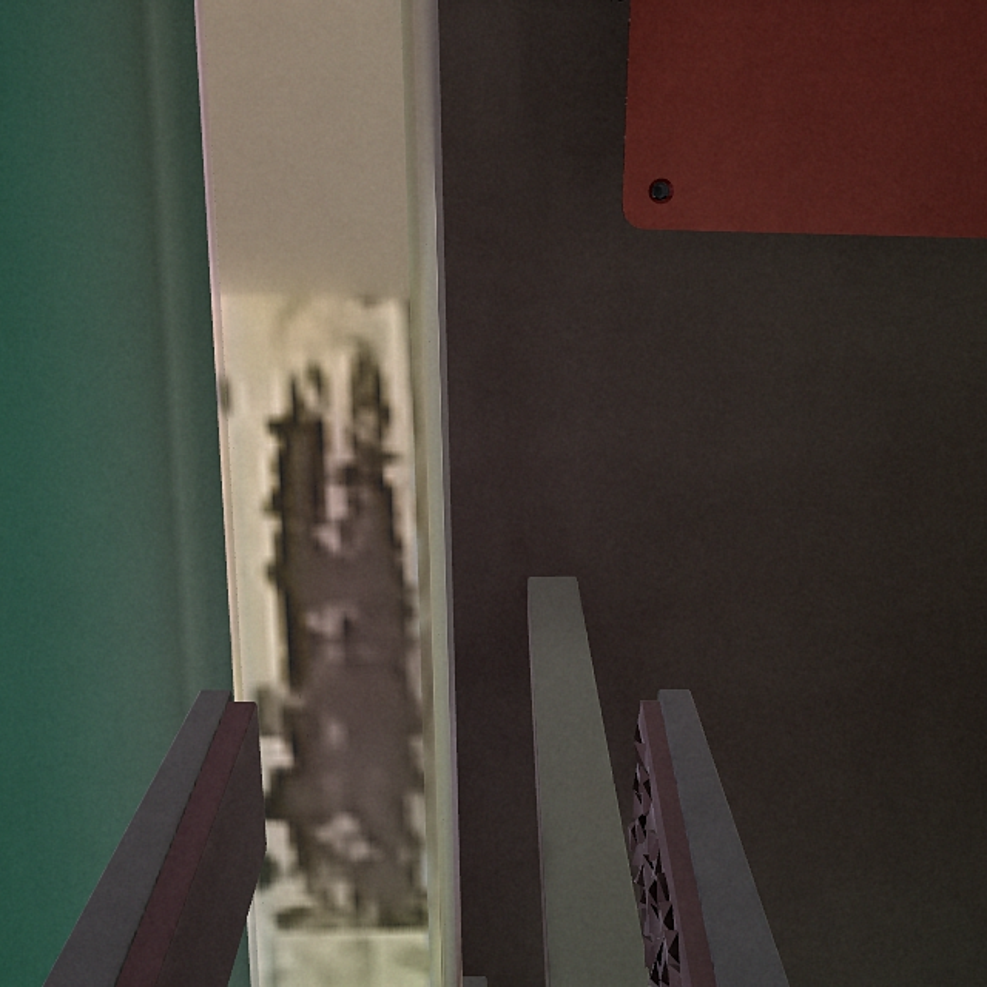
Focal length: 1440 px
Gripper needs to go left or right to reach the point at (233, 531)?
Answer:
left
camera to the point at (221, 489) distance pls
Use cm. Digits only.
Answer:
26.6
If we only count the gripper's forward direction, how far is the point at (233, 531) from the fingertips? Use cm. Digits only.
Answer:
9.8
do i go right to grab the point at (221, 489)? Return a boolean.
Answer:
false
